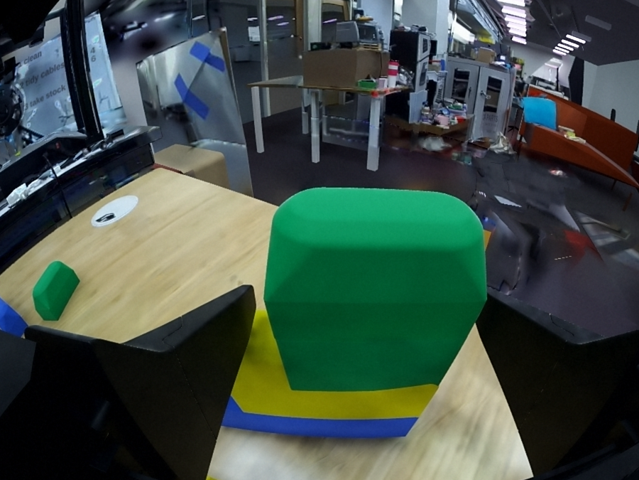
the point at (204, 247) offset from gripper (L/R)	167 mm left
TCP delta to the point at (160, 301)	186 mm left / 72 mm down / 115 mm forward
the green toy brick at (57, 284) left-right relation to gripper	Left
TCP correction for the point at (117, 306)	239 mm left / 74 mm down
gripper advance to level with the green toy brick at (57, 284)	97 mm
